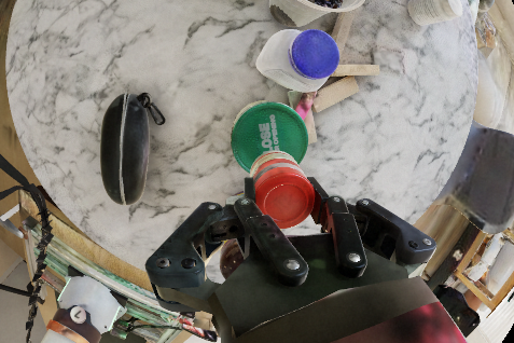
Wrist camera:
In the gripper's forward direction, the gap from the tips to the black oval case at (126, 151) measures 0.07m.
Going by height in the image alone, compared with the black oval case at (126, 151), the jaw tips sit lower.
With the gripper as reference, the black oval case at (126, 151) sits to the left.
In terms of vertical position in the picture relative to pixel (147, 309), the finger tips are further up.
